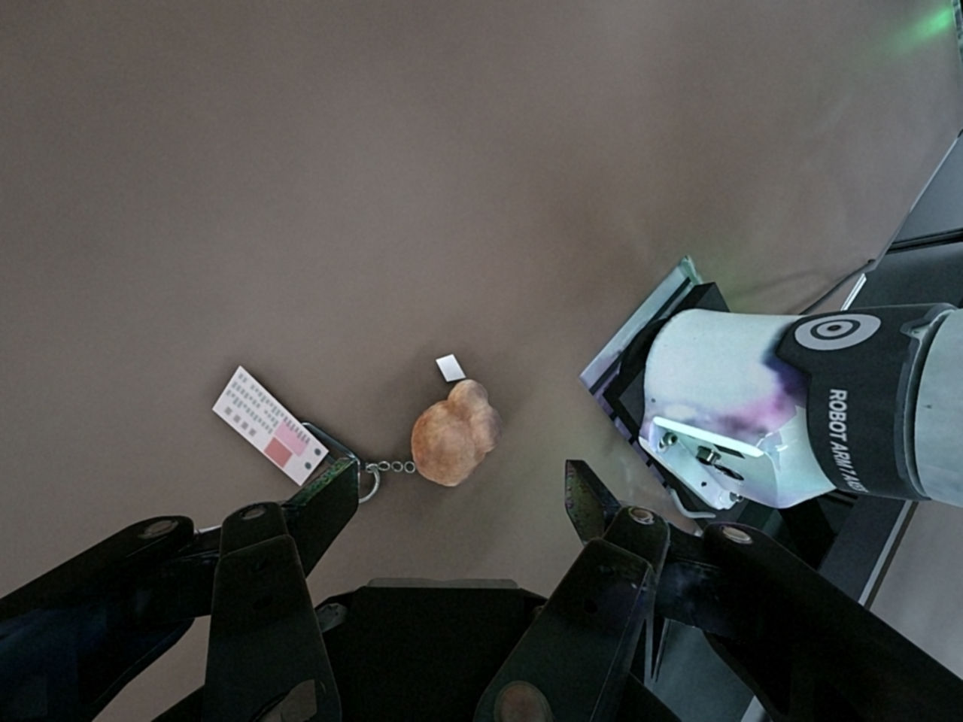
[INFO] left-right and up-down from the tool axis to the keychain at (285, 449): Left 12.1 centimeters / down 1.1 centimeters.
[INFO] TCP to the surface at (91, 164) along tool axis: 3.4 centimeters.
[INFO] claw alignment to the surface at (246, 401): Left 13.8 centimeters / up 2.3 centimeters.
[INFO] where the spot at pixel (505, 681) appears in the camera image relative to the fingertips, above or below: Below.
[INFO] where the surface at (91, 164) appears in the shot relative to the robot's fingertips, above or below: Above.
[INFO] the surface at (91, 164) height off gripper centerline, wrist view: Up 15.5 centimeters.
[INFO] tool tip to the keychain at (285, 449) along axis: 5.5 centimeters.
